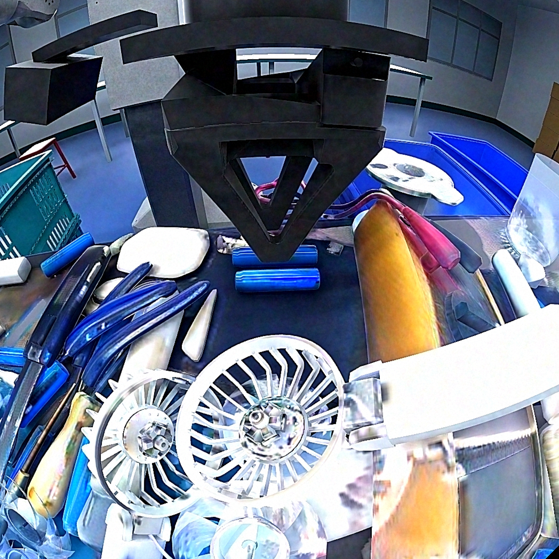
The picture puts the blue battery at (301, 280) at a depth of 6.6 inches.
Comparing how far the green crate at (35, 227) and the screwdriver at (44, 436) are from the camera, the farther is the green crate.
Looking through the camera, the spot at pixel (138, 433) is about 3.5 inches away.
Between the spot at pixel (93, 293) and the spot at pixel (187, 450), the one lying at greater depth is the spot at pixel (93, 293).
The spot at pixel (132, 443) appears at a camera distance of 3.4 inches.
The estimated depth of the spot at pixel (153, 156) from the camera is 21.3 inches.
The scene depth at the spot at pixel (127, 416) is 3.5 inches.
